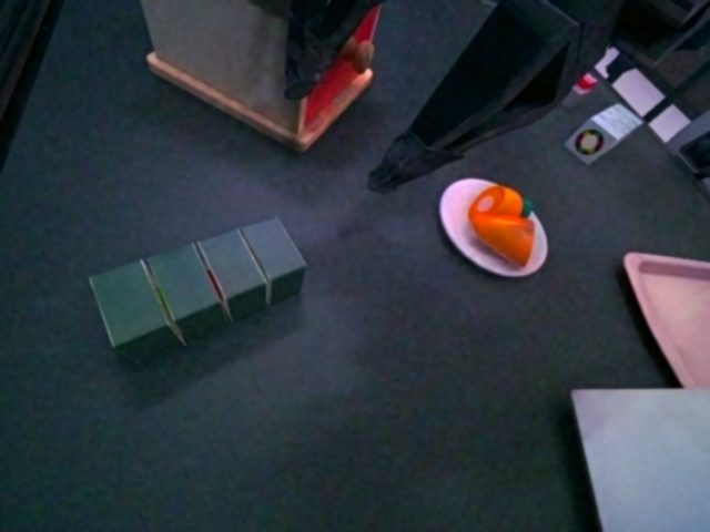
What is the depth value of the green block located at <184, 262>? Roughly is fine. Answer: 15 centimeters.
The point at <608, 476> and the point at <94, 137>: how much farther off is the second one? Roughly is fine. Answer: 6 centimeters.
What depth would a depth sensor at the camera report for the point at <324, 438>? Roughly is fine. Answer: 16 centimeters.
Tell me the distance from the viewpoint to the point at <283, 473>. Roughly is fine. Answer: 15 centimeters.
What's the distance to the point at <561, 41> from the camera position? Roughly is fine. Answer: 8 centimeters.
